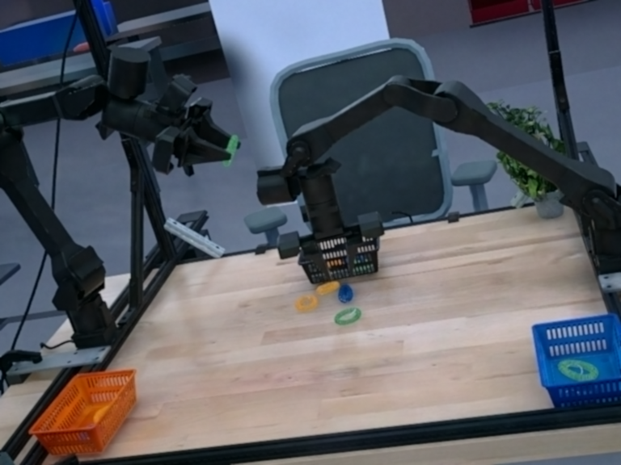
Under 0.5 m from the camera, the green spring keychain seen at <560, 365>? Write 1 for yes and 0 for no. 0
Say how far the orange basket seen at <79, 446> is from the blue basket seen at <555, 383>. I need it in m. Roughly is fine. 0.7 m
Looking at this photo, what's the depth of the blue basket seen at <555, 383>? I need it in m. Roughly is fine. 1.1 m
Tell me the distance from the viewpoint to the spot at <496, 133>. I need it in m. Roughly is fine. 1.3 m
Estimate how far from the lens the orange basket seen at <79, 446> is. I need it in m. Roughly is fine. 1.3 m
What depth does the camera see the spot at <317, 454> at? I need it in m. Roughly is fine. 1.1 m
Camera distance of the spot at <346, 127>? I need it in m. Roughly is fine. 1.4 m
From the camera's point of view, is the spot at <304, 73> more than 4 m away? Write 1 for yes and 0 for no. 0
